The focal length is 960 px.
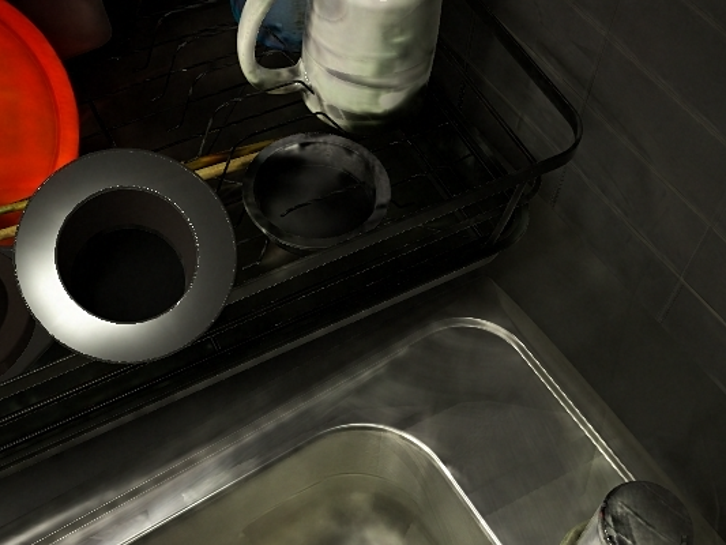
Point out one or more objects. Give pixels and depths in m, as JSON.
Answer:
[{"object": "black cup", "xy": [308, 181], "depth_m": 0.497}, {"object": "black dish rack", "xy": [514, 199], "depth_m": 0.472}]

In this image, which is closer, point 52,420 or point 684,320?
point 52,420

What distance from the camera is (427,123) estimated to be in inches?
23.39

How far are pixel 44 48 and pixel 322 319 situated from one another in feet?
0.69

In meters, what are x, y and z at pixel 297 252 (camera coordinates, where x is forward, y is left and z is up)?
(0.469, 0.032, 0.010)

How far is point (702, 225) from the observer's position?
0.48m

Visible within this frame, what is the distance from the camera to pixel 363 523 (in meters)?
0.60

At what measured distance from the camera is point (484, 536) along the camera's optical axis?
483mm

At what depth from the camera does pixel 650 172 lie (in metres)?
0.50

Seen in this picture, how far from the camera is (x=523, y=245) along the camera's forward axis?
22.78 inches

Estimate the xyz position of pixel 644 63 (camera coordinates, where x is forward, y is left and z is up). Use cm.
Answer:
(46.3, -13.7, 10.2)

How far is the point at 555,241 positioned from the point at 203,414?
23.4cm

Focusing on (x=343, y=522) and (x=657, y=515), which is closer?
(x=657, y=515)

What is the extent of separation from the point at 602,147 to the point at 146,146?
0.27 m

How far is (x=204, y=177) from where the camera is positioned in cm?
53.7

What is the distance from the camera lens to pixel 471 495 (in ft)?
1.60

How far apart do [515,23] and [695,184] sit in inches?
5.61

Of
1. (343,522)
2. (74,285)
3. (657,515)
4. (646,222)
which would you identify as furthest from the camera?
(343,522)
